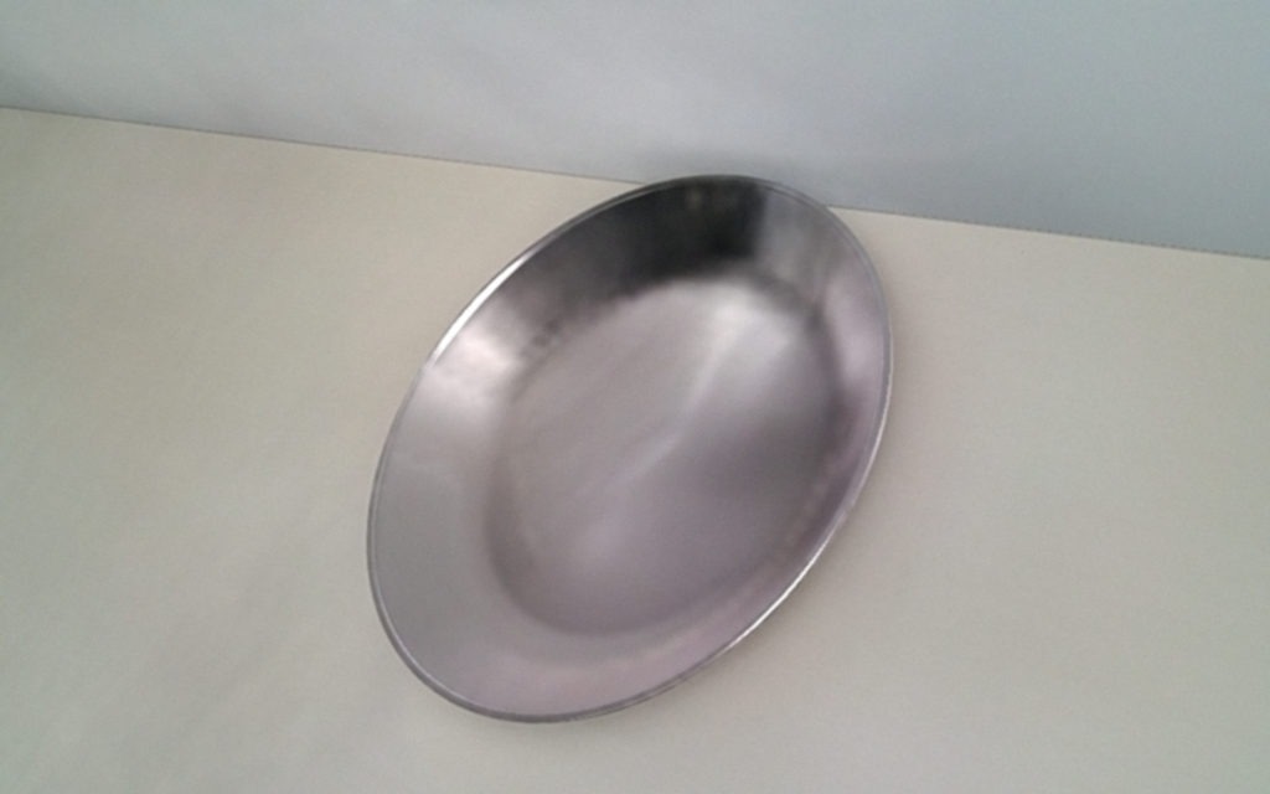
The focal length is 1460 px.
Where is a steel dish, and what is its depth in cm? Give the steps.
Pixel: (571, 515)
Edges: (409, 669), (849, 229)
Apparent size = sqrt((849 - 409)**2 + (669 - 229)**2) = 622 px
Actual size ~ 19.4 cm
Distance = focal length * actual size / apparent size = 1460 * 19.4 / 622 = 45.5 cm
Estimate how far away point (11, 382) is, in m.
0.747
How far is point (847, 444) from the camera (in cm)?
42.2
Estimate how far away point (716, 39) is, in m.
0.430
